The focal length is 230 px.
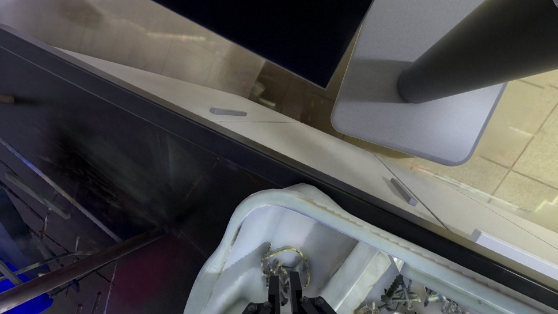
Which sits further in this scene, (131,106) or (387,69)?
(387,69)

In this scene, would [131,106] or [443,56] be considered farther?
[443,56]

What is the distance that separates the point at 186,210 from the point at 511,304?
27.9 centimetres

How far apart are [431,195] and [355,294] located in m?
0.424

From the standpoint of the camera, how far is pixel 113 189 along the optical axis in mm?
296

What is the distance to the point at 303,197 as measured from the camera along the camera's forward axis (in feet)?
0.507

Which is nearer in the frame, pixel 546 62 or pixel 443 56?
pixel 546 62

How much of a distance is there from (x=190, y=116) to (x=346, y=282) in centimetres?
22.1

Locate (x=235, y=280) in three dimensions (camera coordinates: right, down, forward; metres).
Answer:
(-0.042, 0.119, 0.220)

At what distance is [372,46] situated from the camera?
764 mm

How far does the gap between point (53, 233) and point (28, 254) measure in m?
0.097

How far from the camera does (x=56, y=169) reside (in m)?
0.319

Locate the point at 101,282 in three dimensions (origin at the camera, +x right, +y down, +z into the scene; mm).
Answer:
(-252, 177, 327)

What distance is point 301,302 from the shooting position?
15.2 cm

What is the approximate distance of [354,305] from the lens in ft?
0.537

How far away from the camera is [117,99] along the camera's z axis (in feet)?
0.856

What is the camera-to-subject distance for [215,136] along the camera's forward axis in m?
0.234

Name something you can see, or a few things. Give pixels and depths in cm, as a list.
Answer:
- dish rack (54,279): 17.6 cm
- thin flat bar (35,194): 25.0 cm
